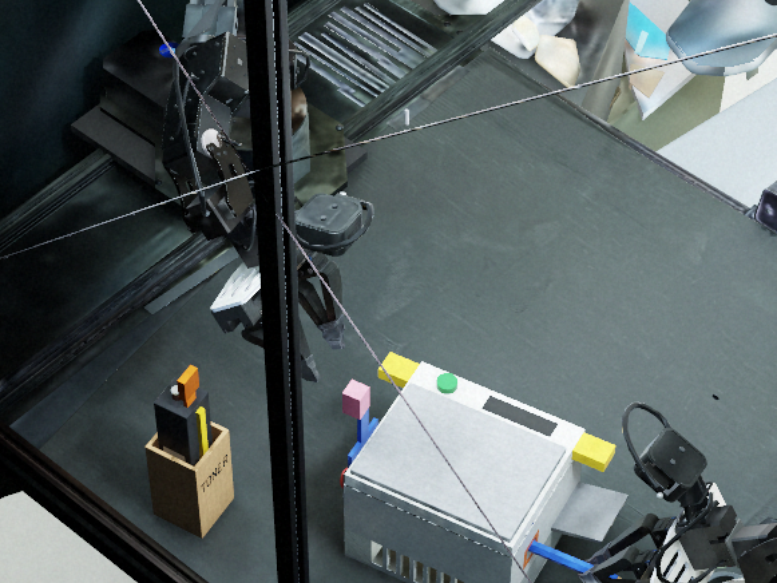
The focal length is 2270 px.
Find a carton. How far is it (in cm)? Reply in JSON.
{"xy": [170, 484], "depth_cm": 211.2}
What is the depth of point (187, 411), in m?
2.040
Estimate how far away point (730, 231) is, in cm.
240.2
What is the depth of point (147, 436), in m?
2.231
